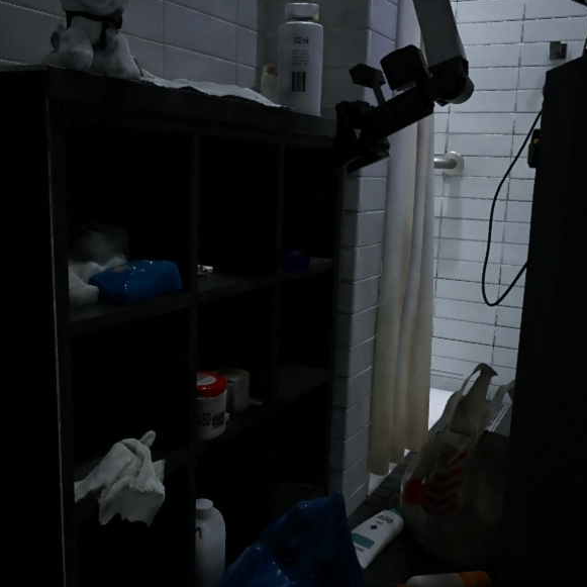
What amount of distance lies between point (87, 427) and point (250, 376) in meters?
0.315

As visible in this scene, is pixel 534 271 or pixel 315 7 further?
pixel 315 7

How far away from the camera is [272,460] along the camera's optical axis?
130.3cm

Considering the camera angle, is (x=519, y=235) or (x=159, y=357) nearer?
(x=159, y=357)

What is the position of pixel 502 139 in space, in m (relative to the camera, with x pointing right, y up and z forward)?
(0.721, 0.529, 2.300)

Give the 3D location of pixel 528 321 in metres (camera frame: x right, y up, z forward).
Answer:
(0.401, -0.048, 1.134)

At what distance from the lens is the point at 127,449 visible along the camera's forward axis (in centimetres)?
93.4

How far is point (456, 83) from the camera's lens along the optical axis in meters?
1.098

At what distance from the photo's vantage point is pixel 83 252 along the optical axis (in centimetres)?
96.2

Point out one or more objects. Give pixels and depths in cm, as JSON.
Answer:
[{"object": "crumpled white cloth", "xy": [114, 482], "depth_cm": 90.4}]

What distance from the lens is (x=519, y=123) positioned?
2266mm

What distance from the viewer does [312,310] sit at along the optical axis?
1.489 m

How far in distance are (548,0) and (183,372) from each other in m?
1.854

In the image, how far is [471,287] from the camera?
2.427m

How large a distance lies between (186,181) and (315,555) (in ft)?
2.234

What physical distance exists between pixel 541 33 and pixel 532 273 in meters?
1.410

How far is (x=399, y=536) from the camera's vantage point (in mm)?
1513

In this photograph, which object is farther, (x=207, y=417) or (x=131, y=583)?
(x=131, y=583)
